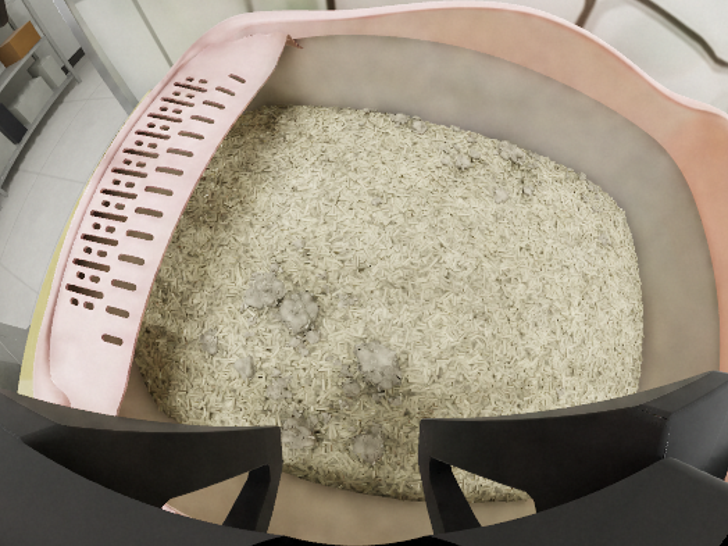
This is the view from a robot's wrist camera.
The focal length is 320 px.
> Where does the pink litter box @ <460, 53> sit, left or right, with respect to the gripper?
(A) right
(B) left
A
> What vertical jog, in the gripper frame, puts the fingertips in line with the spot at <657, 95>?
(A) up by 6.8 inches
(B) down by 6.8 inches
A
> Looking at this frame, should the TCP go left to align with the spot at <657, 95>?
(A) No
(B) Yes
A
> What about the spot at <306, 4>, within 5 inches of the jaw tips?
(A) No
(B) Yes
A
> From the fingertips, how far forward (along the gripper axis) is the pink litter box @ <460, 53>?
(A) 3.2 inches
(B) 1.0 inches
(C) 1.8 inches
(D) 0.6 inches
A
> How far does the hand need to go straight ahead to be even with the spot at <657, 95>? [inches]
1.0 inches
